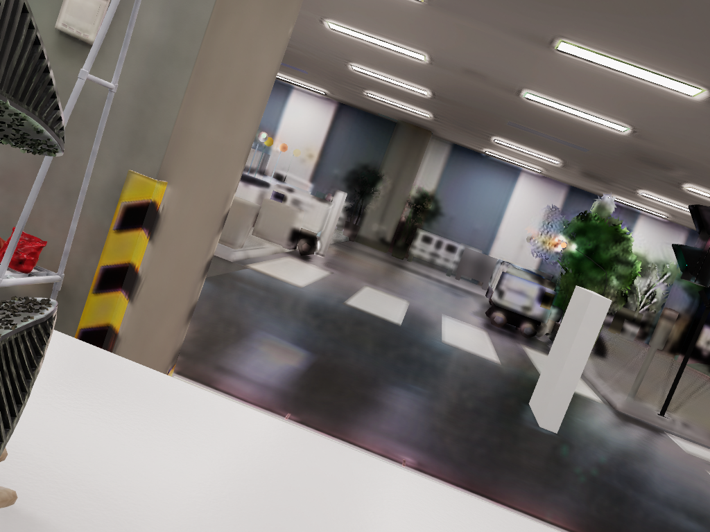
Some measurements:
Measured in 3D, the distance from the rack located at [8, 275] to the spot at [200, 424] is 1.60 metres.
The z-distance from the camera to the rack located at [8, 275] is 1.87 metres.
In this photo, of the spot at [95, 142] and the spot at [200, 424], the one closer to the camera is the spot at [200, 424].
